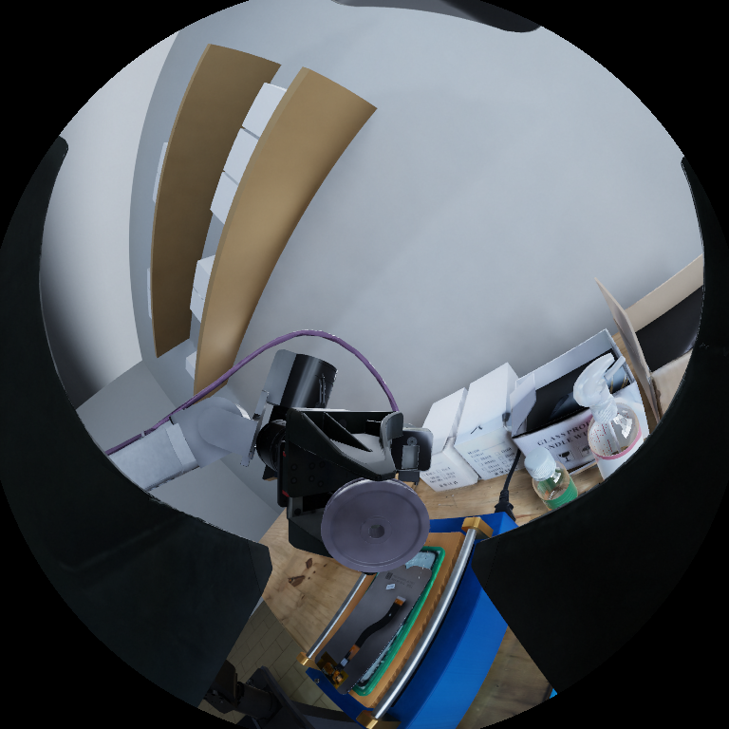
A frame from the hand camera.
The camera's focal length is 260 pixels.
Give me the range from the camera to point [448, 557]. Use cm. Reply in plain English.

The camera is 19.3 centimetres from point [448, 557].

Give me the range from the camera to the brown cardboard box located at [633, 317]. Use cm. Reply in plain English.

The camera is 22.8 centimetres from the brown cardboard box located at [633, 317].

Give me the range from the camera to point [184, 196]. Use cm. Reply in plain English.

The camera is 52.0 centimetres from point [184, 196].

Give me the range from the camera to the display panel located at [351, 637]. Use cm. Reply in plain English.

The camera is 15.7 centimetres from the display panel located at [351, 637].

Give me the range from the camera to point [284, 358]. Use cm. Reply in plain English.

The camera is 26.8 centimetres from point [284, 358].

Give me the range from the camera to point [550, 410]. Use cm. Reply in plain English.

The camera is 30.3 centimetres from point [550, 410].

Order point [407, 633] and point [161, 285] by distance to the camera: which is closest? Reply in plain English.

Going with point [407, 633].

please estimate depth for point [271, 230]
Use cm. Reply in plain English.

Approximately 51.4 centimetres.

